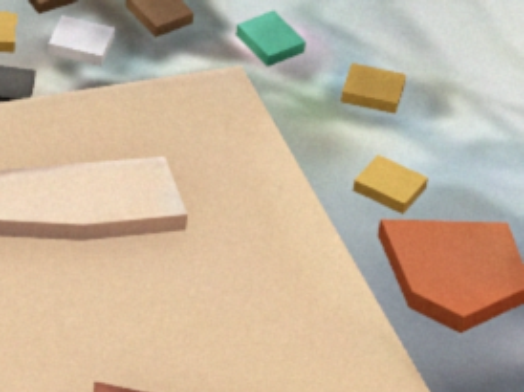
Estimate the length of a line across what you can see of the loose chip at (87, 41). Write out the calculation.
Actual size: about 1.1 cm
Endpoints: (53, 34), (110, 47)
Size in the image = sqrt((110 - 53)^2 + (47 - 34)^2) = 58 px
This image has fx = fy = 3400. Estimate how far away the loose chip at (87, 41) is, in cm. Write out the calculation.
Depth = focal length * actual size / size in the image = 3400 * 1.1 / 58 = 64.5 cm
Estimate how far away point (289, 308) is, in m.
0.603
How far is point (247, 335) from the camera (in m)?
0.598
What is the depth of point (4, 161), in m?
0.628
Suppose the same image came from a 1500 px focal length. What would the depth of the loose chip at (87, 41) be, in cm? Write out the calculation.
Depth = focal length * actual size / size in the image = 1500 * 1.1 / 58 = 28.4 cm
